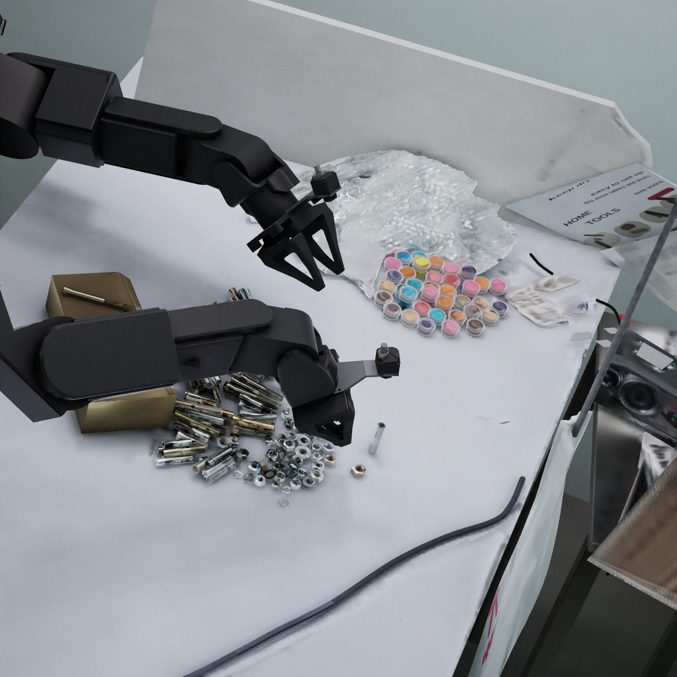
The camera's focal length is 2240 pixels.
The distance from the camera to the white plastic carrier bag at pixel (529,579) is 2.46 meters.
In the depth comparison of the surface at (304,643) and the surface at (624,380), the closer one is the surface at (304,643).
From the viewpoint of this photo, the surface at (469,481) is 2.75 meters away.
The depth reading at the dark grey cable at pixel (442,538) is 2.66 meters.
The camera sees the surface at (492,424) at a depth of 2.84 meters.
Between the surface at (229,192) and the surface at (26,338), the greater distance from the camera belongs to the surface at (229,192).
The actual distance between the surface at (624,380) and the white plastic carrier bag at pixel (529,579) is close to 0.56 meters.
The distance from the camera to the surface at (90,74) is 2.82 meters.
